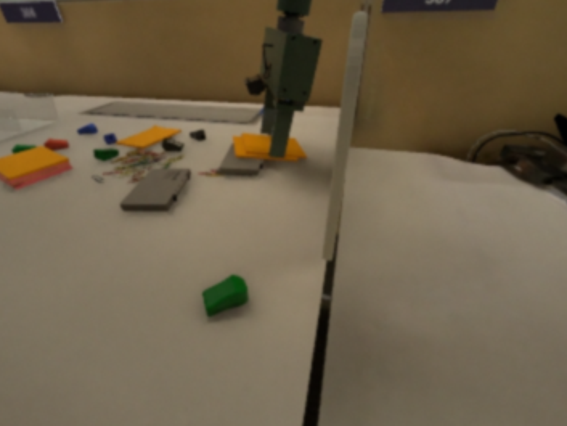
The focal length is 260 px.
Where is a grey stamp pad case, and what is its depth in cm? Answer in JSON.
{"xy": [235, 169], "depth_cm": 38.8}
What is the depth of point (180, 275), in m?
0.241
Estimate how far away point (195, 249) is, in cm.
26.8
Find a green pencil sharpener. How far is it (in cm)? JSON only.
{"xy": [235, 288], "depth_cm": 20.5}
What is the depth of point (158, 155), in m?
0.460
